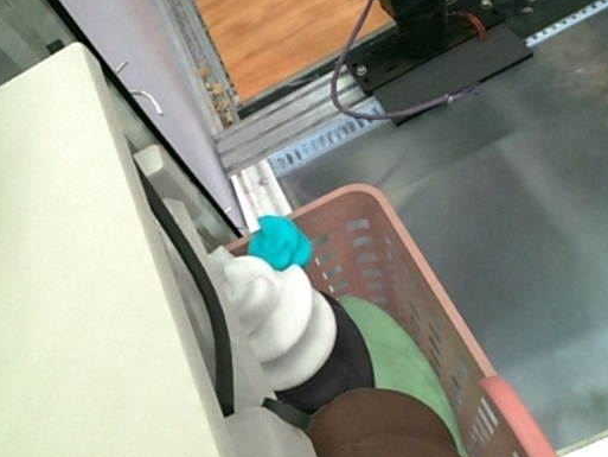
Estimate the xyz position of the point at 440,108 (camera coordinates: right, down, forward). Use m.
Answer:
(0.166, -0.147, 0.657)

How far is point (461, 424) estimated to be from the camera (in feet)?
1.400

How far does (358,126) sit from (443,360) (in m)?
0.368

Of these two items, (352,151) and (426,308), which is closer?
(426,308)

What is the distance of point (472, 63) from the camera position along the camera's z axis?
668 millimetres

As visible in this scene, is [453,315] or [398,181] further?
[398,181]

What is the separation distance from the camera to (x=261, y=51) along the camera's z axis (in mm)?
809

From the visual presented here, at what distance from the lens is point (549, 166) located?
0.579 m

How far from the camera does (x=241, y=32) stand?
84.6 centimetres

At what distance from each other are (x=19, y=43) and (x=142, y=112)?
7.7 cm

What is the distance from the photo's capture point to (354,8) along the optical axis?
79.5 centimetres

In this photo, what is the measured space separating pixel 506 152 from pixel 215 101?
47.1 cm

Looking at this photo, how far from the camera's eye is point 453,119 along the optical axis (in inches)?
25.34

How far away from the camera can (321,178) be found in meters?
0.653

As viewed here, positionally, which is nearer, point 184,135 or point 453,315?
point 453,315

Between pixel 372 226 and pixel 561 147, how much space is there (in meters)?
0.289

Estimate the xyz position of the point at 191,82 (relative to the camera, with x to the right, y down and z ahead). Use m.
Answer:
(-0.208, -0.267, 0.940)
